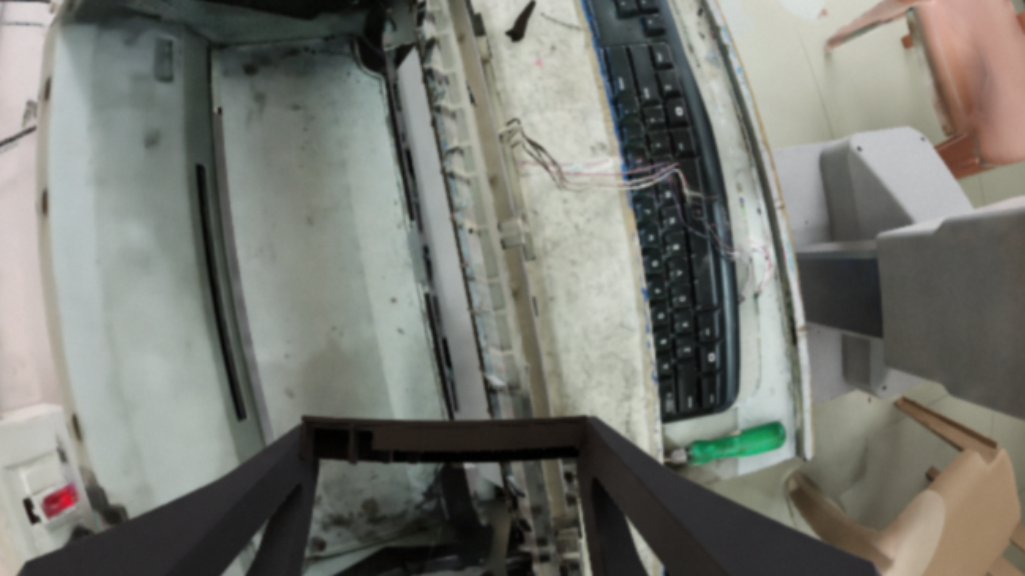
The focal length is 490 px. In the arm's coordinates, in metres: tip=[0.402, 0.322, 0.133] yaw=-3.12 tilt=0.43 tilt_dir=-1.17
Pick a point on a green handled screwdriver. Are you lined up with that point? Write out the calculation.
Green handled screwdriver: pixel (697, 456)
Where the gripper would land: (487, 364)
Offset right in the image ≈ 0.151 m
Offset up in the image ≈ -0.112 m
Image right, in the arm's axes = (cos(yaw), sin(yaw)) = (cos(-3.12), sin(-3.12)) = (-1.000, -0.022)
Image up, in the arm's axes = (-sin(yaw), cos(yaw)) = (0.022, -1.000)
Move = offset right × image right + offset up × image up = 0.151 × (-1.000, -0.022) + (-0.112) × (0.022, -1.000) = (-0.153, 0.109) m
Target = tip + move = (0.402, 0.322) + (-0.153, 0.109) = (0.249, 0.431) m
Distance to move = √((-0.153)² + 0.109²) = 0.188 m
Lined up (within 0.02 m)? 0.188 ≥ 0.02, so no
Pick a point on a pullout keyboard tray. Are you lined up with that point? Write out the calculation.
Pullout keyboard tray: pixel (763, 385)
Where the gripper would land: (487, 364)
Offset right in the image ≈ 0.213 m
Offset up in the image ≈ -0.064 m
Image right, in the arm's axes = (cos(yaw), sin(yaw)) = (cos(-3.12), sin(-3.12)) = (-1.000, -0.022)
Image up, in the arm's axes = (-sin(yaw), cos(yaw)) = (0.022, -1.000)
Move = offset right × image right + offset up × image up = 0.213 × (-1.000, -0.022) + (-0.064) × (0.022, -1.000) = (-0.214, 0.059) m
Target = tip + move = (0.402, 0.322) + (-0.214, 0.059) = (0.188, 0.381) m
Distance to move = √((-0.214)² + 0.059²) = 0.222 m
Lined up (within 0.02 m)? 0.222 ≥ 0.02, so no
